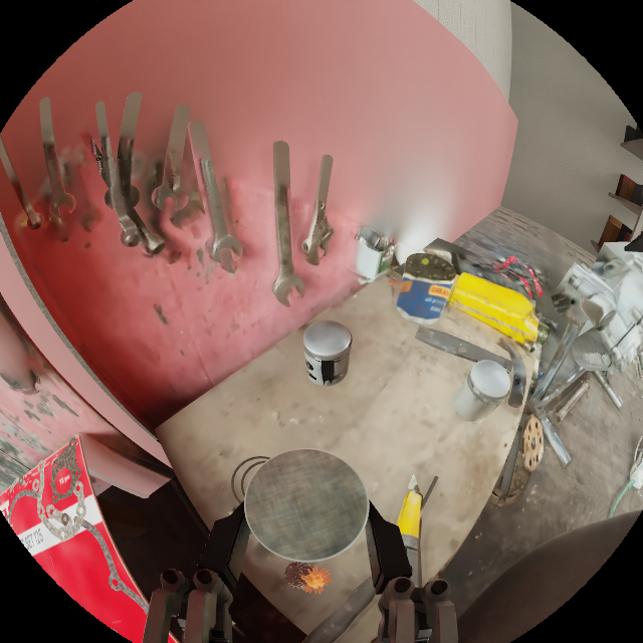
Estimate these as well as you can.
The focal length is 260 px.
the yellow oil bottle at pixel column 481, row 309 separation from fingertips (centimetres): 42
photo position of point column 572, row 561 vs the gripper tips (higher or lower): lower
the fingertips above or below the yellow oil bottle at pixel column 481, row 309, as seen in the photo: below
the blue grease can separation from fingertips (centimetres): 33
